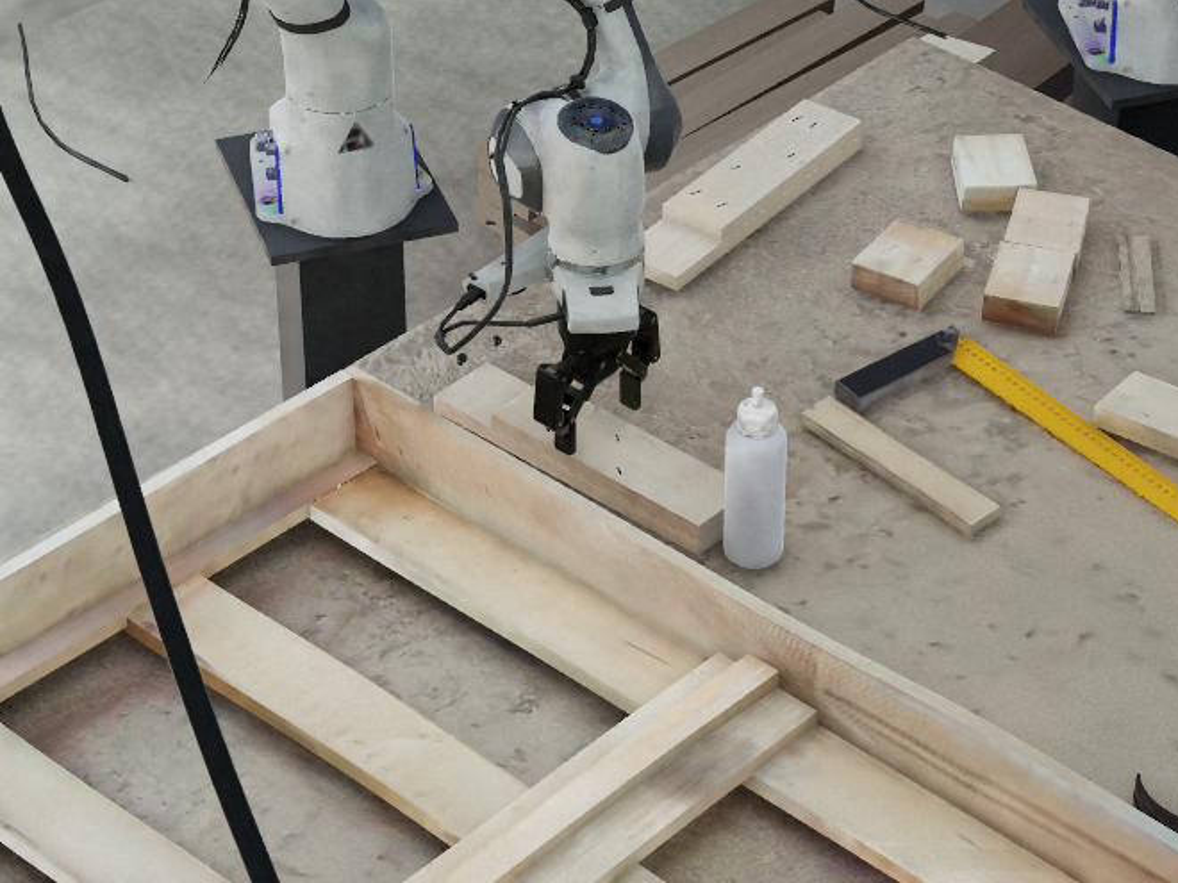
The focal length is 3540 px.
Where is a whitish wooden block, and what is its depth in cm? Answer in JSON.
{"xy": [1005, 161], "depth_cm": 375.2}
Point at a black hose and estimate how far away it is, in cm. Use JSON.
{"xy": [34, 225], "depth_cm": 267.2}
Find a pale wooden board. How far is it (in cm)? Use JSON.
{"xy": [1166, 416], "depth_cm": 340.5}
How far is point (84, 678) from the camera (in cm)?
310.3
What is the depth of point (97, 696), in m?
3.085
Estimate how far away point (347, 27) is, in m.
3.510
